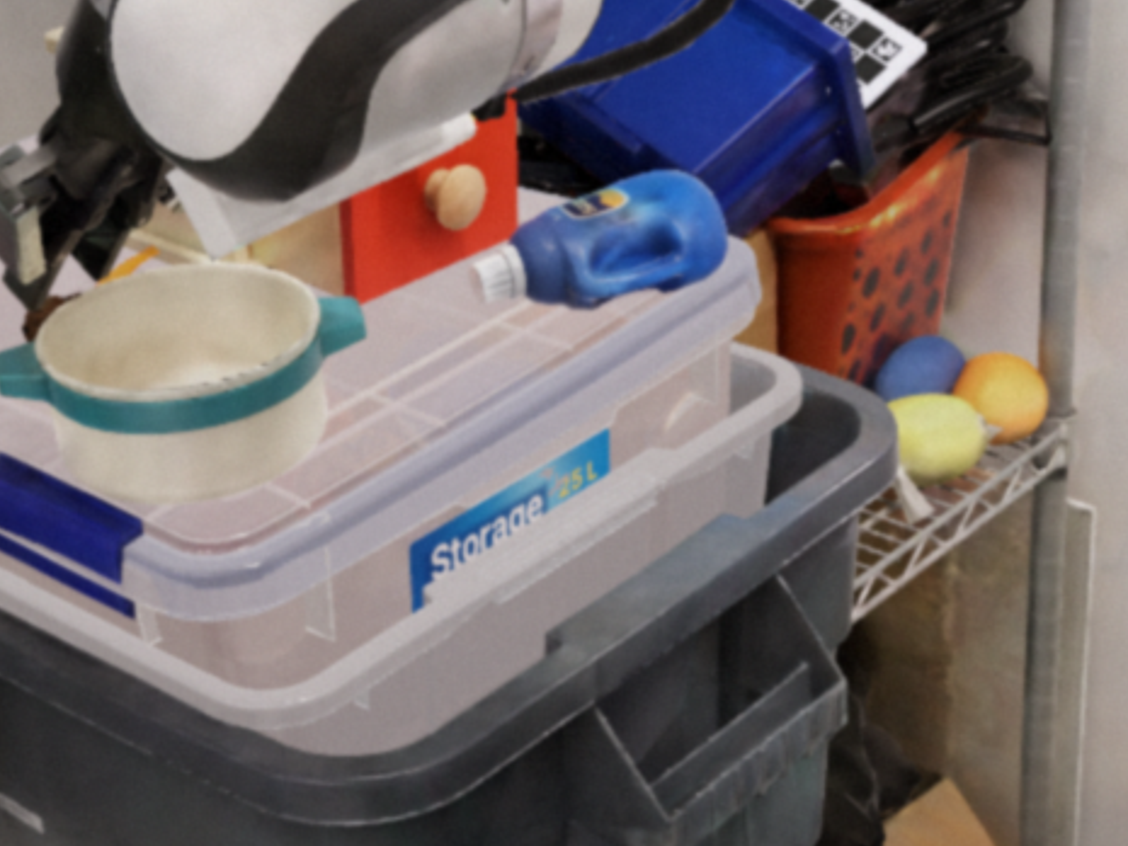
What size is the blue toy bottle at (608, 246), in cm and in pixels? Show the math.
Actual span ~ 12.6 cm
Edges: (471, 288), (722, 213)
Span in the image = sqrt((722 - 471)**2 + (288 - 213)**2) = 262 px
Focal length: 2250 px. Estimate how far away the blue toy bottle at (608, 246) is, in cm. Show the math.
Distance from the camera = focal length * actual span / span in the image = 2250 * 12.6 / 262 = 108.2 cm
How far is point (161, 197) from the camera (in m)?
0.970
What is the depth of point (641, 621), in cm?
97.7
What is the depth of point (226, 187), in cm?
70.1
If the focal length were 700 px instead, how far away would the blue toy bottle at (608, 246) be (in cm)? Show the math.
Distance from the camera = focal length * actual span / span in the image = 700 * 12.6 / 262 = 33.7 cm
